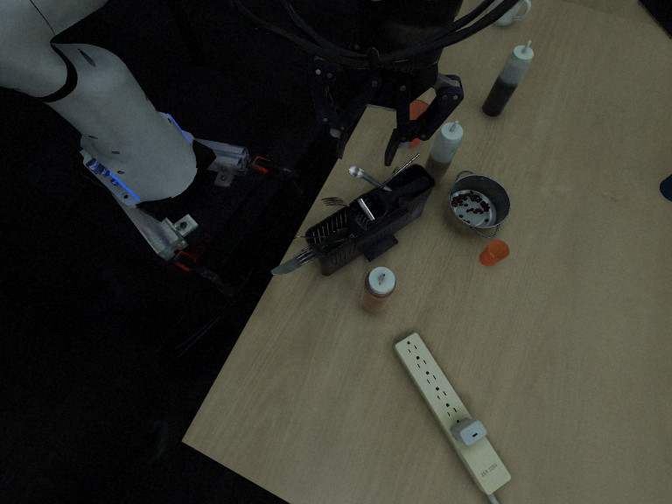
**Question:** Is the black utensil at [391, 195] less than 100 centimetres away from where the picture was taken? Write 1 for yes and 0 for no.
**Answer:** 1

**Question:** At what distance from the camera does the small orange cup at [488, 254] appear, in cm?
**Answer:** Roughly 63.9 centimetres.

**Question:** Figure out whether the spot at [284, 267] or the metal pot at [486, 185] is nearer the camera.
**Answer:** The spot at [284, 267] is closer to the camera.

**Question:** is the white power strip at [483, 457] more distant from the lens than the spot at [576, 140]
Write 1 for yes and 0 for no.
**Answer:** 0

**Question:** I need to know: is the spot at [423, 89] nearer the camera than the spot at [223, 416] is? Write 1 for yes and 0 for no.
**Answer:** 1

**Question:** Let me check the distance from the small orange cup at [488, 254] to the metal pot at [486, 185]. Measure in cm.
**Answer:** Around 16.2 centimetres, point to point.

